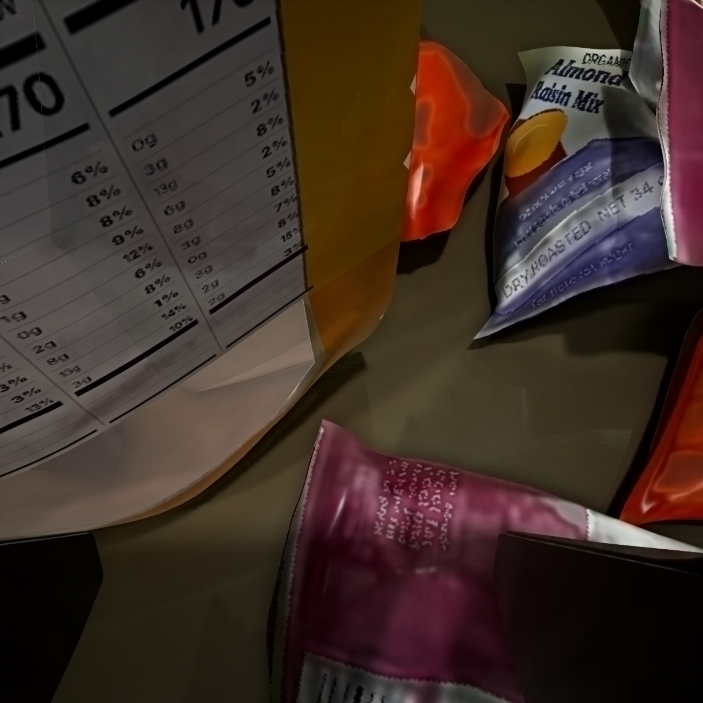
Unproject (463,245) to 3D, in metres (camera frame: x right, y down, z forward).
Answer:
(0.038, -0.036, 0.236)

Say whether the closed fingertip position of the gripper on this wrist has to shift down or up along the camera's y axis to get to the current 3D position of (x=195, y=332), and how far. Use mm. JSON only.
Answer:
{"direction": "up", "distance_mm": 41}

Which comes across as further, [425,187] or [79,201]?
[425,187]

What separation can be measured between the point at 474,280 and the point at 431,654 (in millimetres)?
119

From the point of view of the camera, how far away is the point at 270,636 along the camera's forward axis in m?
0.16

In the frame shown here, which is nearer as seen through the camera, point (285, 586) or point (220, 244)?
point (220, 244)

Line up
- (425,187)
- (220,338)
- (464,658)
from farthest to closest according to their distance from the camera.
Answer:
(425,187)
(464,658)
(220,338)

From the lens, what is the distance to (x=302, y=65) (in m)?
0.08

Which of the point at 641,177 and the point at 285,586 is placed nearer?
the point at 285,586

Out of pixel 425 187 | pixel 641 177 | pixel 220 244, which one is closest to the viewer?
pixel 220 244

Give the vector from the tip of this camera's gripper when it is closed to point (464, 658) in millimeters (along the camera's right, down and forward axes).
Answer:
(36, 32, 27)

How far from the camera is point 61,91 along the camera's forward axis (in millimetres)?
65

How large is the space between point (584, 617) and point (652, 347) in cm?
15.6

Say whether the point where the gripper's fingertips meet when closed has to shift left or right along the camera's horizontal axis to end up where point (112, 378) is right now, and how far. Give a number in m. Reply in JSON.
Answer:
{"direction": "left", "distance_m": 0.027}

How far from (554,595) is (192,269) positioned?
6.8 centimetres

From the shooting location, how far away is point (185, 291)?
104 millimetres

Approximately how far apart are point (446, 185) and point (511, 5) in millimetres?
115

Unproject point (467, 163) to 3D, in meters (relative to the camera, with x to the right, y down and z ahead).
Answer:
(0.037, -0.060, 0.223)

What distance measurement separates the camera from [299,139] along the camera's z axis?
0.302ft

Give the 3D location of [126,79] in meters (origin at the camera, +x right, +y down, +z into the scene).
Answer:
(-0.022, -0.026, 0.068)

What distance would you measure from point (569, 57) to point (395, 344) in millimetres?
115

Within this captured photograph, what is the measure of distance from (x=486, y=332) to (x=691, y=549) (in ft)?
0.26

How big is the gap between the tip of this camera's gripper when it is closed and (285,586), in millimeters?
37

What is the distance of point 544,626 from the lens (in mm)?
100

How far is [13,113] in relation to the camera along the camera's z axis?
2.53 inches

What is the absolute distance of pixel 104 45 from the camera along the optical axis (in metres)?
0.06

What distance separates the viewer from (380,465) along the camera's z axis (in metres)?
0.17
